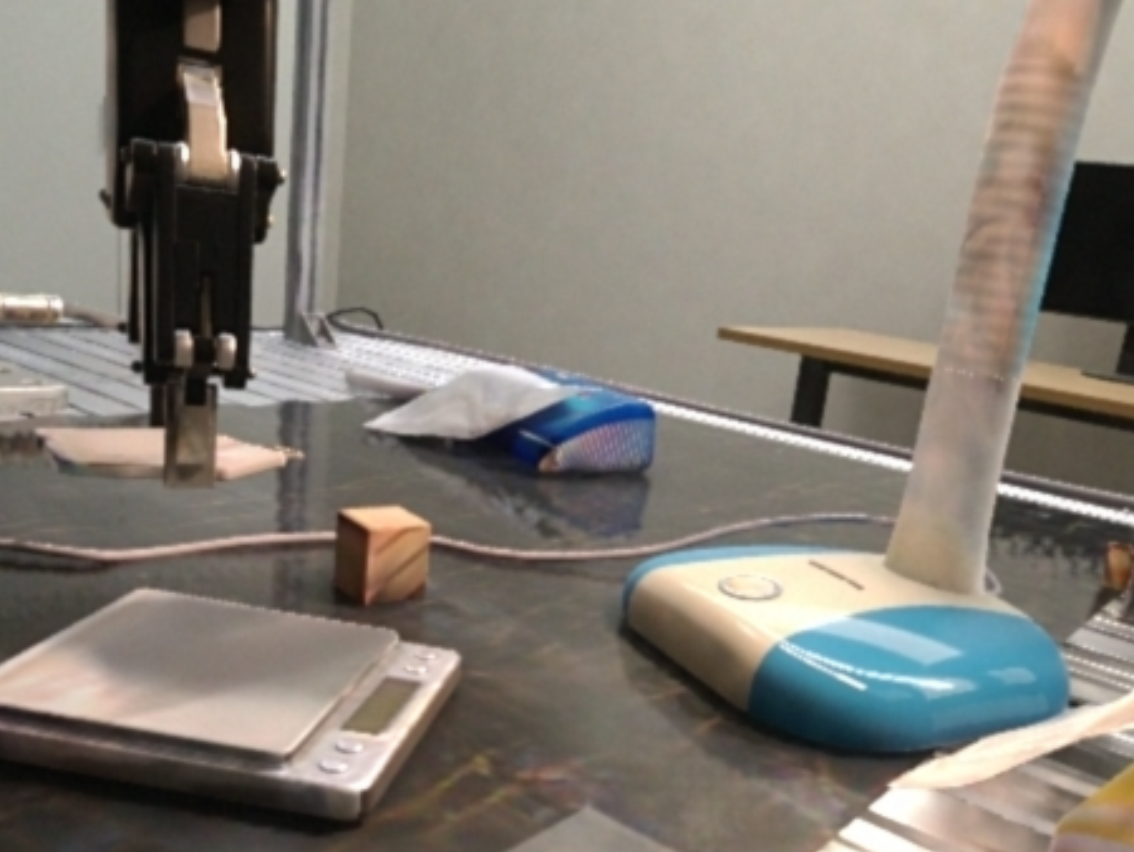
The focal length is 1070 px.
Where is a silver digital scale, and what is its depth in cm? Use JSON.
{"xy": [240, 732], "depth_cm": 30.2}
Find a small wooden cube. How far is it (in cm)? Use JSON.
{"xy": [366, 555], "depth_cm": 44.8}
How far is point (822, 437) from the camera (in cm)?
102.2
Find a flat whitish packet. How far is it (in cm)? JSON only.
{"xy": [99, 452], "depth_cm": 38.5}
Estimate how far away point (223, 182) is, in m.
0.333
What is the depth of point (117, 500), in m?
0.553
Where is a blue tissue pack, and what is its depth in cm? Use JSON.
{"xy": [477, 399], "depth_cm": 77.3}
